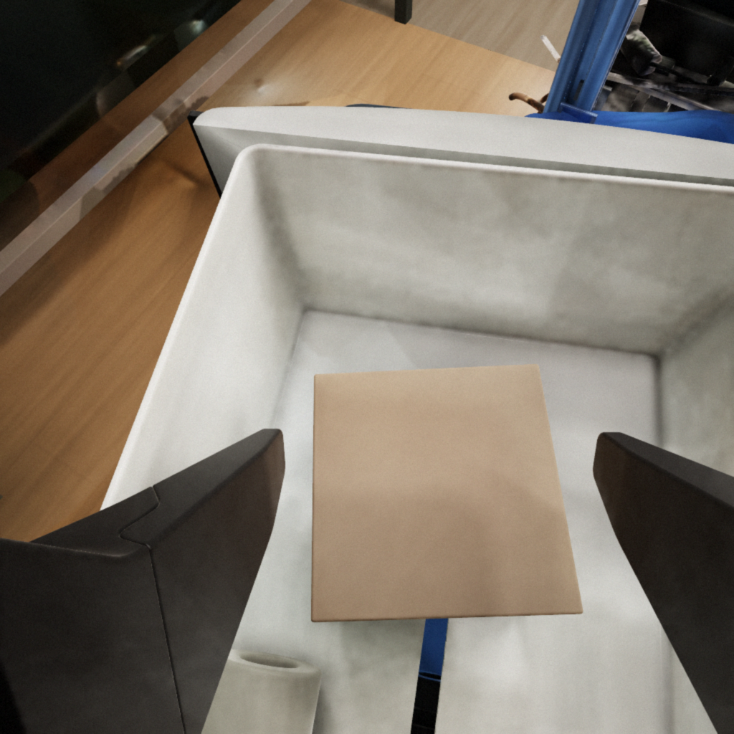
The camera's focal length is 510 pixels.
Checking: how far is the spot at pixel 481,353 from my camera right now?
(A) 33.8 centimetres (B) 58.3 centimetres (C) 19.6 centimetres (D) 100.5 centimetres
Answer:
(C)
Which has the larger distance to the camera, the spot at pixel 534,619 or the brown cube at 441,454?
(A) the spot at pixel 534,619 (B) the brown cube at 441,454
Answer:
(A)
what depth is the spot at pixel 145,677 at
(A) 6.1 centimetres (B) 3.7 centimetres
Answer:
(A)
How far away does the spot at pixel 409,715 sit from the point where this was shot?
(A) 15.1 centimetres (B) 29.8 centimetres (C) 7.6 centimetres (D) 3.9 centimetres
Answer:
(A)
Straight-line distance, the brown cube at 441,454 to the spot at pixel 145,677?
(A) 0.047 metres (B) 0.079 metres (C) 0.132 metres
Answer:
(B)
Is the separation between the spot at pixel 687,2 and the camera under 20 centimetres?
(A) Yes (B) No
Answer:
(B)
